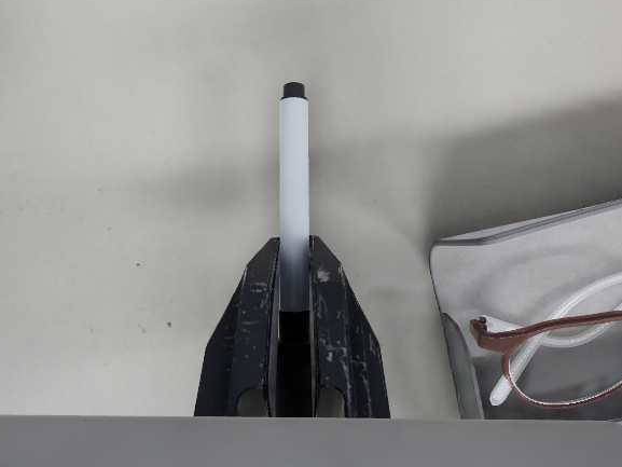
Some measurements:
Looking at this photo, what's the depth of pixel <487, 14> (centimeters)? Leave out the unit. 16.1
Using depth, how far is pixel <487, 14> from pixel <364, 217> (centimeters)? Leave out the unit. 10.1
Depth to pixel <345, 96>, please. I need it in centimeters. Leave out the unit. 16.0
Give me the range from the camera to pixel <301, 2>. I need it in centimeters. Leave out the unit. 15.8
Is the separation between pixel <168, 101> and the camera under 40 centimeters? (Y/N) Y.
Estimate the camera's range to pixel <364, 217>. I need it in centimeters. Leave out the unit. 16.2
